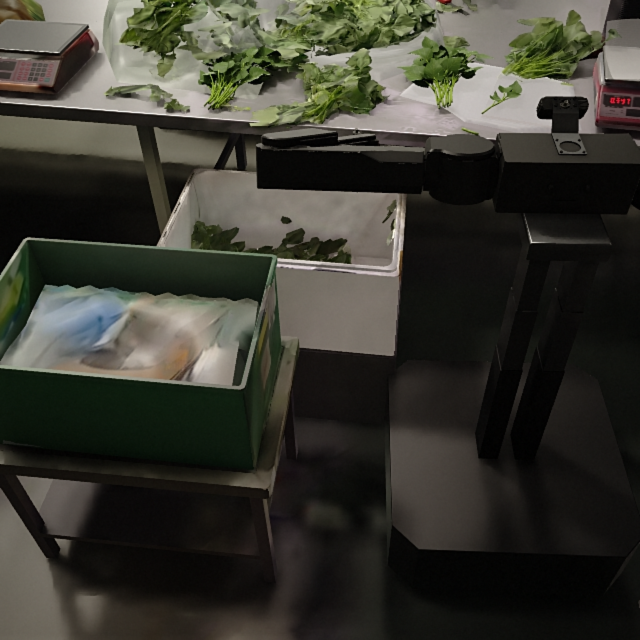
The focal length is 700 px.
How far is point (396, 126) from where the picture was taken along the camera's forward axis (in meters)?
1.937

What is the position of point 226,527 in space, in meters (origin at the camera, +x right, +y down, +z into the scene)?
(-0.244, 0.540, 1.826)

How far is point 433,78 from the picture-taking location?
2.060 metres

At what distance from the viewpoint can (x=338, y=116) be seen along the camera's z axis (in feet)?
6.505

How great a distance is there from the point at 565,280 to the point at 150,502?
120.1cm

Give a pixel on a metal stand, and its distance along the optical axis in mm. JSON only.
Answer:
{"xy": [196, 522], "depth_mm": 1838}

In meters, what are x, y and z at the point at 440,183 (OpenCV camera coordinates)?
(0.236, -0.268, 1.375)

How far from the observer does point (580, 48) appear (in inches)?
83.14

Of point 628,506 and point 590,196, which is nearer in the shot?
point 590,196

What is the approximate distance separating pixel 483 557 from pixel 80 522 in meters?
1.036

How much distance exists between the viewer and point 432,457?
6.041 feet

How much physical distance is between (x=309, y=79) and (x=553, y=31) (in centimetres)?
79.6

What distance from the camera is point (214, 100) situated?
2042mm

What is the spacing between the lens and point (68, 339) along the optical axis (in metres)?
1.576

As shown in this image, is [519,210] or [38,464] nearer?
[519,210]

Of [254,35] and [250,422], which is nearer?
[250,422]

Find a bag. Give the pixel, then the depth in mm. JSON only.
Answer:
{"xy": [167, 54], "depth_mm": 2216}

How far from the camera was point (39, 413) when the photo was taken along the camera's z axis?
1.483 m

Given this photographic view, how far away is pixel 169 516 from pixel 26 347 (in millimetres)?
602

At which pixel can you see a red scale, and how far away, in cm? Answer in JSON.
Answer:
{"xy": [42, 66], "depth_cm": 209.1}
